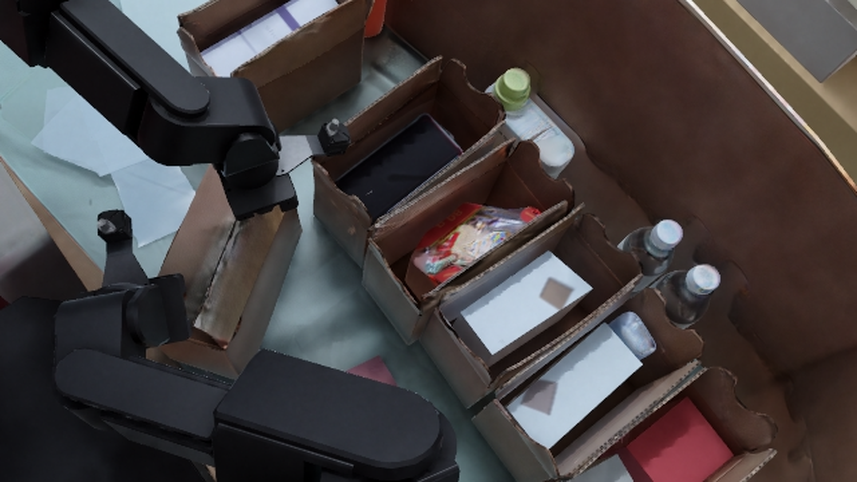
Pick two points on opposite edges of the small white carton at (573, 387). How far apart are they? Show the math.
Actual size ≈ 6.7 cm
Edge pixels: (552, 364), (593, 409)
Apparent size = sqrt((593 - 552)^2 + (409 - 364)^2) = 61 px
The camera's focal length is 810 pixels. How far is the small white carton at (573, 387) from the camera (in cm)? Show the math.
Distance = focal length * actual size / apparent size = 810 * 6.7 / 61 = 89.0 cm
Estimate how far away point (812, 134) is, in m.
0.753
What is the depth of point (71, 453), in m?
1.231
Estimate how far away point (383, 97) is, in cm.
96.5
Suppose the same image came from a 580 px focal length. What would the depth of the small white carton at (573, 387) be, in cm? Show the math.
Distance = focal length * actual size / apparent size = 580 * 6.7 / 61 = 63.7 cm
